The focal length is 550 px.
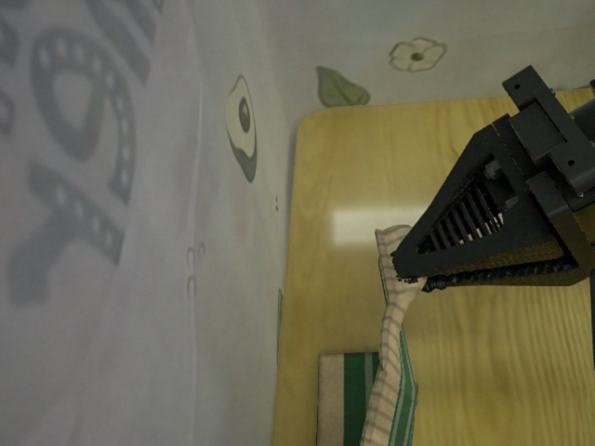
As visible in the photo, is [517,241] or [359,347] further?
[359,347]

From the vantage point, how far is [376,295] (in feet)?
1.782

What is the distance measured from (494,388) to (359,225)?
0.680ft

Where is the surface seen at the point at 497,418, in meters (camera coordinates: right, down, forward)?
(0.173, 0.169, 0.471)

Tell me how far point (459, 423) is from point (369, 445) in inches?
9.97

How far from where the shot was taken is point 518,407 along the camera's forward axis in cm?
47.3

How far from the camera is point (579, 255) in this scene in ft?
0.762

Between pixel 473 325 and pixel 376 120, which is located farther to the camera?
pixel 376 120

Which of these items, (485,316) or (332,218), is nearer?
(485,316)

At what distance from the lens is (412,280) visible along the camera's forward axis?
0.882ft

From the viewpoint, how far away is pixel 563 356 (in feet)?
1.605

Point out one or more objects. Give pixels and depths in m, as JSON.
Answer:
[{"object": "short trousers", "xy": [354, 411], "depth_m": 0.481}]

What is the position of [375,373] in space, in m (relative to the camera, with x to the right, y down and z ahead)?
(0.070, 0.136, 0.493)

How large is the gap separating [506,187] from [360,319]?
1.014 ft

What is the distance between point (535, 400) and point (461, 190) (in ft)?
0.984

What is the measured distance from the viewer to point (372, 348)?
516mm

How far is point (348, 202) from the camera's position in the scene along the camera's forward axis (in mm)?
603

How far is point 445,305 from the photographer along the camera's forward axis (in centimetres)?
52.8
